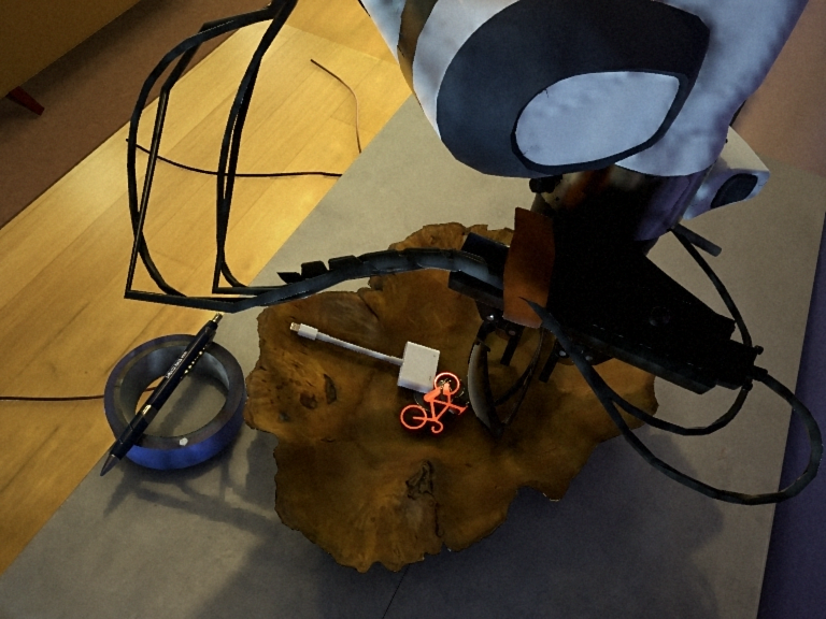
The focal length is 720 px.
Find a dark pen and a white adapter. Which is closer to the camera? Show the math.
Dark pen: pixel (152, 404), depth ≈ 48.6 cm
White adapter: pixel (419, 356), depth ≈ 54.7 cm
Comparison: 48.6 < 54.7
Closer to the camera: dark pen
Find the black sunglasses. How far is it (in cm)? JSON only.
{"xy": [475, 378], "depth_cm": 52.1}
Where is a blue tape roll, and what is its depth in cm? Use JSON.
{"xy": [166, 449], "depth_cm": 47.9}
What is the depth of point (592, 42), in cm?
25.4
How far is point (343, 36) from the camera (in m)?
2.156
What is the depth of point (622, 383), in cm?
54.0
